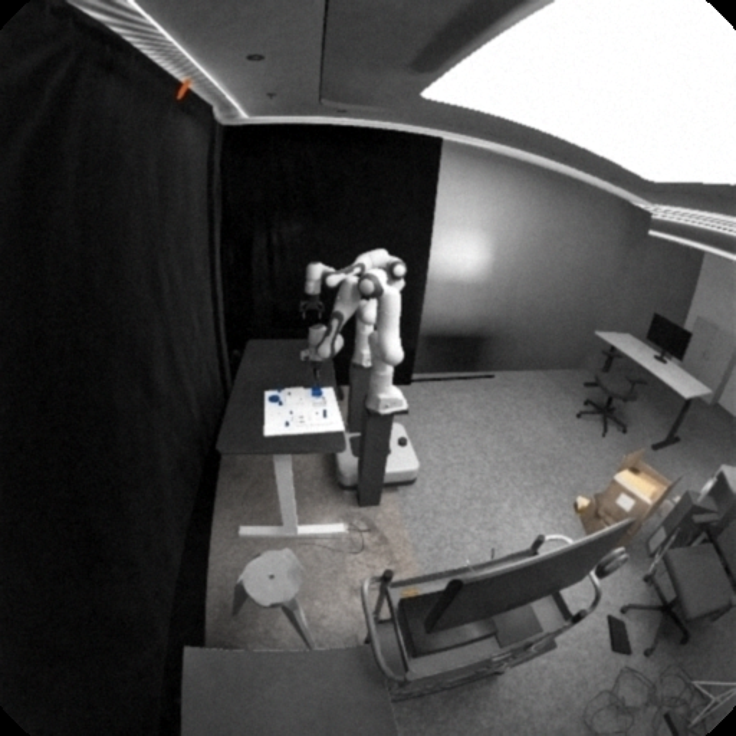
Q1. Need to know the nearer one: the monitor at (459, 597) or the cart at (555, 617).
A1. It's the monitor.

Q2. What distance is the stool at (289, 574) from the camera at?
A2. Its depth is about 1.23 meters.

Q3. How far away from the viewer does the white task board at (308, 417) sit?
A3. Around 1.68 meters.

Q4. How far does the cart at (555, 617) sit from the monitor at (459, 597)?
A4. ~0.63 meters

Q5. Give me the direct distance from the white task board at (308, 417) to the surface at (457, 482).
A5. 1.32 meters or so.

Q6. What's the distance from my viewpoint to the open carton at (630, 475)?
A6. 1.62 meters from the camera.

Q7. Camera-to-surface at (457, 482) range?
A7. Somewhere near 2.38 meters.

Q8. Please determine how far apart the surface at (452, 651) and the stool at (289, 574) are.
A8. They're about 0.74 meters apart.

